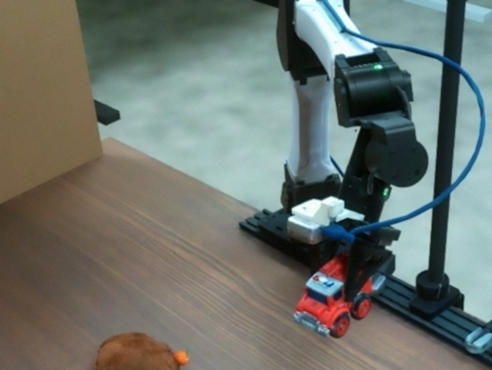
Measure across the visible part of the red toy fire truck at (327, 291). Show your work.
Real size ≈ 7.2 cm
Endpoints: (313, 275), (350, 319)
Size in pixels = sqrt((350 - 313)^2 + (319 - 275)^2) = 57 px
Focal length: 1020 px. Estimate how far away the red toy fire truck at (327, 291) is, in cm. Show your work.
Depth = focal length * real size / size in pixels = 1020 * 7.2 / 57 = 128.8 cm
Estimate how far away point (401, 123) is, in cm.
112.2
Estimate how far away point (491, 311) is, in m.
2.731
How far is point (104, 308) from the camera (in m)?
1.619
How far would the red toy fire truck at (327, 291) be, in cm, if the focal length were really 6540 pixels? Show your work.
Depth = focal length * real size / size in pixels = 6540 * 7.2 / 57 = 826.1 cm
